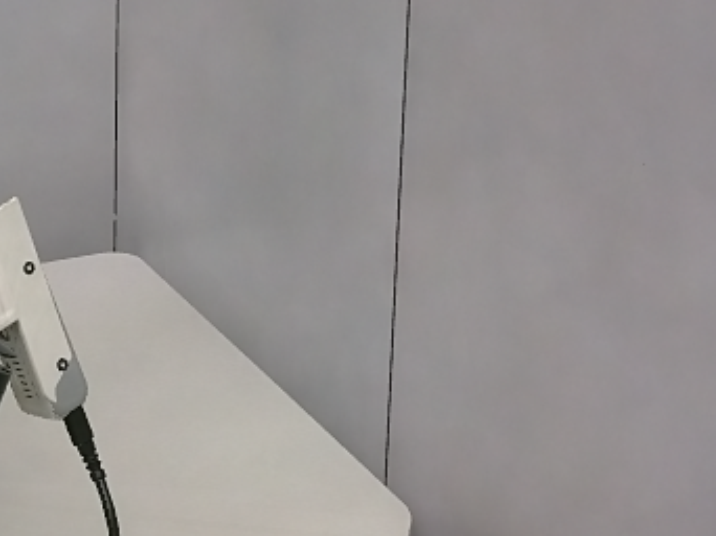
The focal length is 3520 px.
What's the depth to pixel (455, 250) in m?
1.93 meters
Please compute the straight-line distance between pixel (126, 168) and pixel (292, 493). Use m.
0.37 meters
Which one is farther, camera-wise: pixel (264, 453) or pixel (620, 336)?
Pixel (264, 453)
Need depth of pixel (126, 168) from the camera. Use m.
2.33 meters
